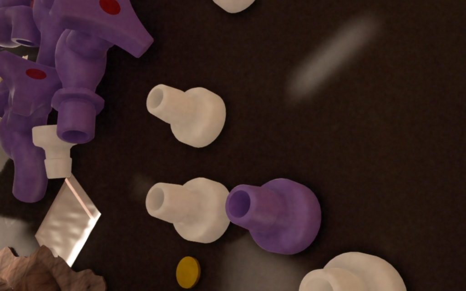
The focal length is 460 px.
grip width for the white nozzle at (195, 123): 2.2 centimeters
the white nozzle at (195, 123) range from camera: 18.5 centimeters
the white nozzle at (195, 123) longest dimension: 3.3 centimeters
